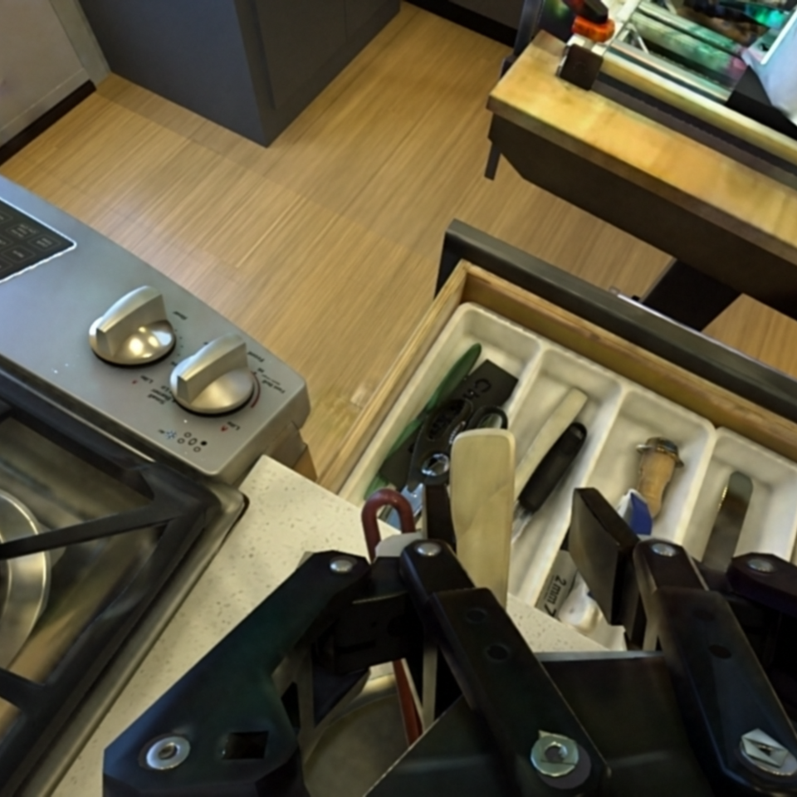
Teleop check: in the wrist view, should I jog up or down to line up with the cast iron stove grate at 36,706, and how far? No need to be exact.
That's 14 cm down, gripper frame.

Up or down, and how much, to bring the fingers in line with the open grey drawer at 559,308 in the wrist camera picture? No need to be exact.
Just 3 cm up.

Give the lateral move that would center the gripper on the range knob at 207,381. No need to be exact.
16 cm to the left.

Can you tell me the distance from the gripper's fingers to the red handled utensil at 371,506? No need to be exact.
About 6 cm from the red handled utensil at 371,506.

How long is a straight line from the fingertips to the wooden handled utensil at 658,462? No need to be exact.
43 cm, roughly.

Q: lateral offset of the cast iron stove grate from the end effector's fingertips. No need to be exact.
About 21 cm to the left.

